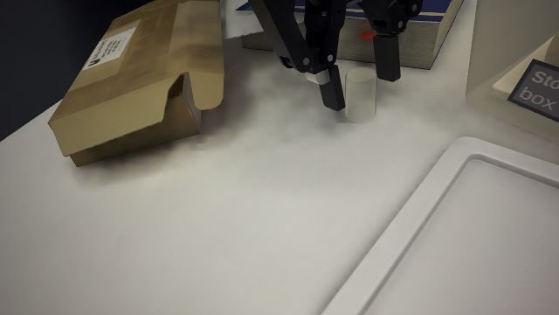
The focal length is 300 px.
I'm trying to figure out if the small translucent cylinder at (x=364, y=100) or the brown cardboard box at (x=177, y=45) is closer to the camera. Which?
I'd say the small translucent cylinder.

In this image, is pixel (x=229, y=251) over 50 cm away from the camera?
no

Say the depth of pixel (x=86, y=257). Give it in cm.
It's roughly 21.3 cm from the lens.

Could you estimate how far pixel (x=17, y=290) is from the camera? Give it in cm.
20.4 cm.

